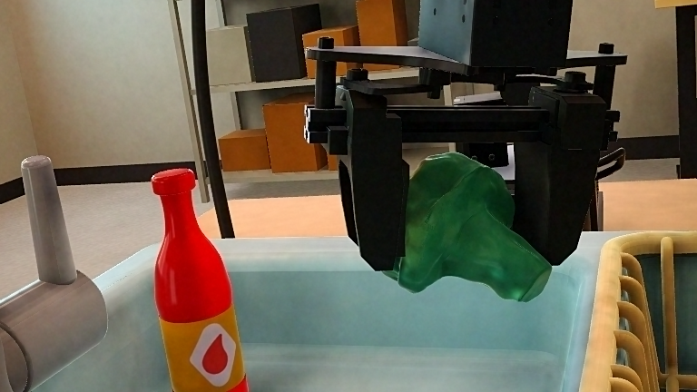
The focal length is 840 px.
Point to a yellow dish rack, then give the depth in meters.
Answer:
(609, 377), 0.239 meters

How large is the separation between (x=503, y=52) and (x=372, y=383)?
20.9 centimetres

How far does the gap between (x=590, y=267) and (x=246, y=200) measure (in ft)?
2.302

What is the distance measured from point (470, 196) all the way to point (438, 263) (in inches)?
0.95

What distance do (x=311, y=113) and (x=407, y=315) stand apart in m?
0.172

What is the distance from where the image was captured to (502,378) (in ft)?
1.229

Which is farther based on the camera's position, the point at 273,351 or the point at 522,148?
the point at 273,351

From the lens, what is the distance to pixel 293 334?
42.1cm

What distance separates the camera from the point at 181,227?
0.356 metres

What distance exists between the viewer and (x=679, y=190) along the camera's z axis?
83.1 centimetres

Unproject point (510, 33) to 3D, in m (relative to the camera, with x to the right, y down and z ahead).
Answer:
(0.042, -0.042, 0.219)

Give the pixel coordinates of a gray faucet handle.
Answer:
(56, 308)

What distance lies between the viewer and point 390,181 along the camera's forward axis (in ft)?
0.822

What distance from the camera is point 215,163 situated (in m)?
0.723

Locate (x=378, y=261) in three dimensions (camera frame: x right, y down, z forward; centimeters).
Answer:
(0.9, 2.0, 25.9)

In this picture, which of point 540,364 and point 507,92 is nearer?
point 540,364

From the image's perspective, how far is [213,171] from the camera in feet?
2.372

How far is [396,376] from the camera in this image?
390 millimetres

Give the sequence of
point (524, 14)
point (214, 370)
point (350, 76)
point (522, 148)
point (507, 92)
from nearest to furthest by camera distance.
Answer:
point (524, 14) < point (350, 76) < point (522, 148) < point (214, 370) < point (507, 92)

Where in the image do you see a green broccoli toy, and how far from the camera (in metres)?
[452,200], 0.265 metres
